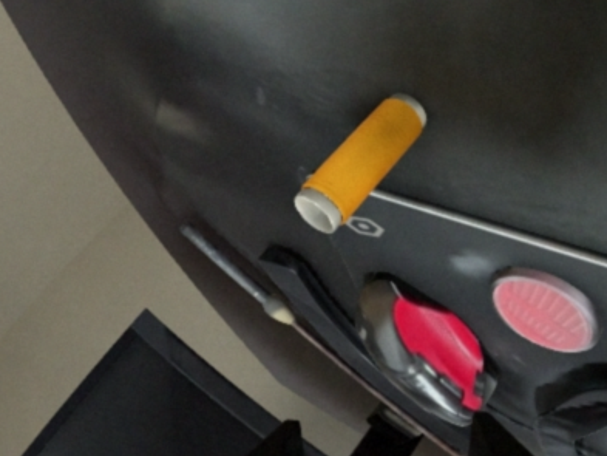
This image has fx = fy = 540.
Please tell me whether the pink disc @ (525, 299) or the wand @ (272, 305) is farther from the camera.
the wand
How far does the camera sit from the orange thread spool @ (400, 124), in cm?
18.3 cm
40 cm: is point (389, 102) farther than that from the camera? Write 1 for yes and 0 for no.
0
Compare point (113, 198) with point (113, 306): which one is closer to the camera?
point (113, 306)
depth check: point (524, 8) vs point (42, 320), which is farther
point (42, 320)
